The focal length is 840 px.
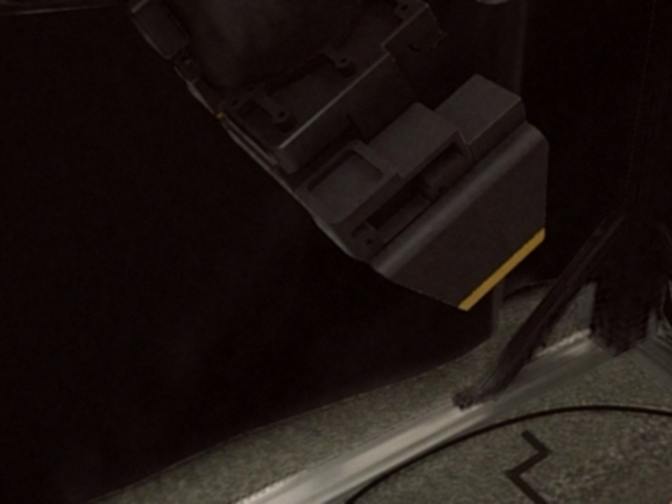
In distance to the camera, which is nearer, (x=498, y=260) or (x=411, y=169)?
(x=411, y=169)

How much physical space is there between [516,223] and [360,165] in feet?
0.169

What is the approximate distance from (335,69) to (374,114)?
18 mm

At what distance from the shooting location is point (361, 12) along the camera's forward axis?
24.7 centimetres

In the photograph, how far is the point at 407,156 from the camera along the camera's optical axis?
8.95 inches

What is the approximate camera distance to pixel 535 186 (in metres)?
0.244

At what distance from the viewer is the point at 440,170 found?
0.757 ft

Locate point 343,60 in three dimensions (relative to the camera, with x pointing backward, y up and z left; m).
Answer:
(-0.234, 0.053, -0.002)

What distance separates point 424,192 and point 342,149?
0.086 ft

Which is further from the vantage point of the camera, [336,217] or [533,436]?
[533,436]

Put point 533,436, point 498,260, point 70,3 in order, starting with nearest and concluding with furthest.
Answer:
point 70,3
point 498,260
point 533,436

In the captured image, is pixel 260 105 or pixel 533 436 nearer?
pixel 260 105

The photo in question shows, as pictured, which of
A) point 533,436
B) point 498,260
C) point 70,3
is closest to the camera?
point 70,3

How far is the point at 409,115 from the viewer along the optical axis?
0.237 meters

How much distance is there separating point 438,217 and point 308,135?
0.043 m

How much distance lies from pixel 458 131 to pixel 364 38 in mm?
41

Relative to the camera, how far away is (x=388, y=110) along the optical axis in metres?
0.235

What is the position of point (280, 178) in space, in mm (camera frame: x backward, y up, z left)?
(-238, 21, 16)

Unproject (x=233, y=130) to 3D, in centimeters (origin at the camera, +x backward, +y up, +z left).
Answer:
(-26.1, 3.7, 3.2)

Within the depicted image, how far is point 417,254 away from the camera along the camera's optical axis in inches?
9.16

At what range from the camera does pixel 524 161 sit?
0.236 m

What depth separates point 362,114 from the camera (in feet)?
0.756
